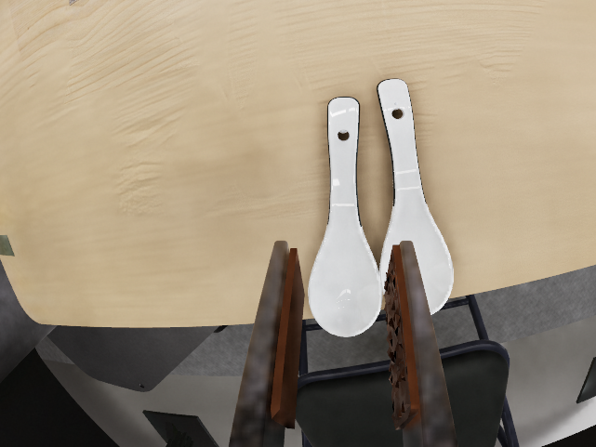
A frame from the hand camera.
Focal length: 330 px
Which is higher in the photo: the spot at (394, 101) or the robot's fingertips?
the spot at (394, 101)
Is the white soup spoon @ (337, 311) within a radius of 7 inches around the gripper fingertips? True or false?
true
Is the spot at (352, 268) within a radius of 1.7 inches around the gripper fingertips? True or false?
false
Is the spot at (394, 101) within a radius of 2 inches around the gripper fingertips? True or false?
false
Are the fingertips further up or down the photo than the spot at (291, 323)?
up
